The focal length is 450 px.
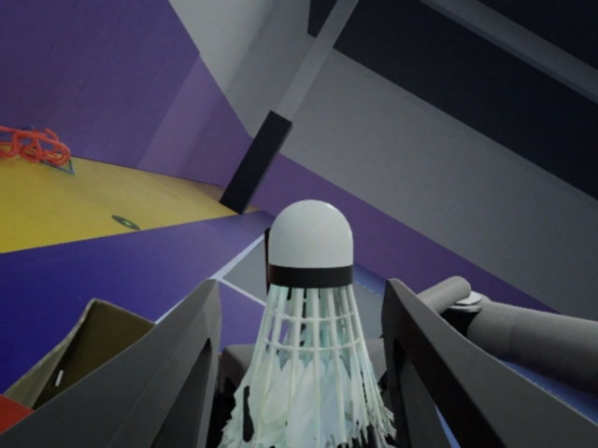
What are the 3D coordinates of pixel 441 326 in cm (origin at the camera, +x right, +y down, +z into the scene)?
(2.7, 1.9, 8.6)

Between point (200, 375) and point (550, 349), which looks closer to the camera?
point (200, 375)

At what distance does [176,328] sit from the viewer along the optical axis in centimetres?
8.4

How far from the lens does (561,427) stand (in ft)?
0.188

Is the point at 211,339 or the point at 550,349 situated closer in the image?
the point at 211,339

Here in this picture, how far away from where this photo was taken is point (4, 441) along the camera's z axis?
0.054 meters

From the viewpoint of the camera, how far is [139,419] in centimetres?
6.3

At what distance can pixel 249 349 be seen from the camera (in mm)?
195

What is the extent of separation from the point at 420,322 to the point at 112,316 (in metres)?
0.724

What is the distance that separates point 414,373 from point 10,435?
7.8 centimetres

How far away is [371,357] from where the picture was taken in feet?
0.558

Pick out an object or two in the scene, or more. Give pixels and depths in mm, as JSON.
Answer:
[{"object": "white shuttlecock", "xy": [327, 371], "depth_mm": 125}]

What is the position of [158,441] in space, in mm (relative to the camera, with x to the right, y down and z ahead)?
(-29, 46, 94)

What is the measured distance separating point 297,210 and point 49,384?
0.760 m

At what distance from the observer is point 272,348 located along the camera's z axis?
5.11 inches

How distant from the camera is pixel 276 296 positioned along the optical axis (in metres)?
0.136

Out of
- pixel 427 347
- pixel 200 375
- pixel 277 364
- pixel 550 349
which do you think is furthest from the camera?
pixel 550 349
